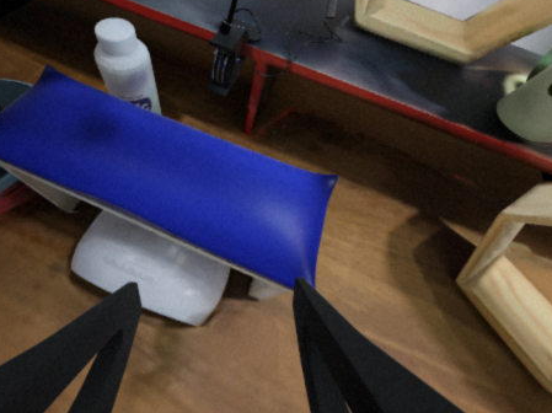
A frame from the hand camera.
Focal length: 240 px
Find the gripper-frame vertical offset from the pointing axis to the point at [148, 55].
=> 10.3 centimetres up
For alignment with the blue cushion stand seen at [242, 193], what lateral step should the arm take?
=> 1.1 centimetres right
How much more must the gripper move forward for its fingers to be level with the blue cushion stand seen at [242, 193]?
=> approx. 10.7 centimetres
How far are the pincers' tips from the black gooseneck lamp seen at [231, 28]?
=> approx. 27.2 centimetres
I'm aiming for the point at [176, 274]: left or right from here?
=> left
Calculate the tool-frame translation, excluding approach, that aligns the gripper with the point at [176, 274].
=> 5.6 centimetres left and 10.8 centimetres down
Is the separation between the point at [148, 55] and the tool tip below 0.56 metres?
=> yes
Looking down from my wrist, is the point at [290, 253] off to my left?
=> no
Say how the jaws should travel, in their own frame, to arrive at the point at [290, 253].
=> 4.7 centimetres right, 4.6 centimetres down and 8.0 centimetres forward
